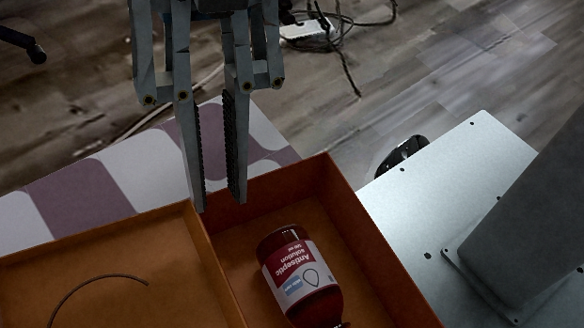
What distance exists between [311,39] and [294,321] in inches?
57.64

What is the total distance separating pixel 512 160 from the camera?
1.061 meters

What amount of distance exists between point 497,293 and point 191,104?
77.0 centimetres

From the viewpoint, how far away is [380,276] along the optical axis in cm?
37.9

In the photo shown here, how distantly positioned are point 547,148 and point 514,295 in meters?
0.307

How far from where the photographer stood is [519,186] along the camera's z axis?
0.706 m

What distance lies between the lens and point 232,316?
0.312 metres

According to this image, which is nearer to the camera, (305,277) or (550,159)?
(305,277)

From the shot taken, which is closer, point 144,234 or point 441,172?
point 144,234

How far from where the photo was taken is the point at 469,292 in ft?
2.866

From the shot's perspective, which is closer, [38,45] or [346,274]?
[346,274]

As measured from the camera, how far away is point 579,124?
0.585 metres

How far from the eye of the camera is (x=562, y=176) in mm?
638

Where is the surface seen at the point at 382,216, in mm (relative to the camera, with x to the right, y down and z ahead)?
(177, 103, 948)

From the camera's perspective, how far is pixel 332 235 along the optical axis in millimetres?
425

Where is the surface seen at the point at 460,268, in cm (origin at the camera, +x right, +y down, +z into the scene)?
(30.6, 19.0, 88.6)

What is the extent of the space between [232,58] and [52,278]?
18.7 centimetres

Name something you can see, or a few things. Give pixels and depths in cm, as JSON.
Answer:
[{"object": "office chair", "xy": [19, 39], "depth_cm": 145.8}, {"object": "small red bottle", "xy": [303, 266], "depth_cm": 35.4}]
